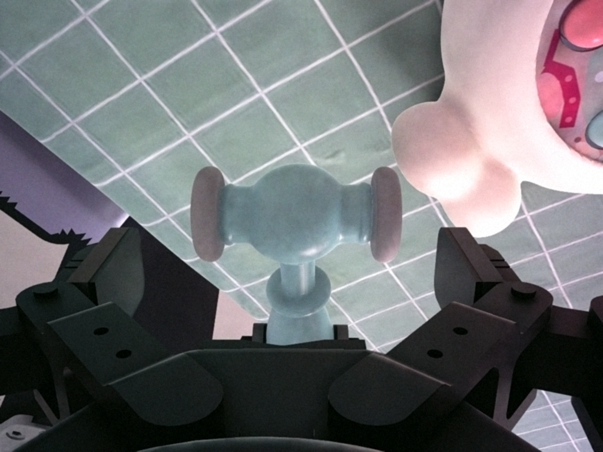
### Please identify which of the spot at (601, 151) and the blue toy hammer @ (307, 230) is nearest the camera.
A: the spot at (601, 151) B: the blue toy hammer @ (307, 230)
B

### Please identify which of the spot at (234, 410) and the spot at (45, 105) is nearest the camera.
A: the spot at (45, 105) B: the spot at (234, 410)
B

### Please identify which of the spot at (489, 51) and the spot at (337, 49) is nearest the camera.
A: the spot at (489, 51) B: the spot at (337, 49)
A

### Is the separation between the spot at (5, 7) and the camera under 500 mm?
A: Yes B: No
A

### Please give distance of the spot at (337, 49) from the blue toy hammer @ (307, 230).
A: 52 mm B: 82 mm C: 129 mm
C

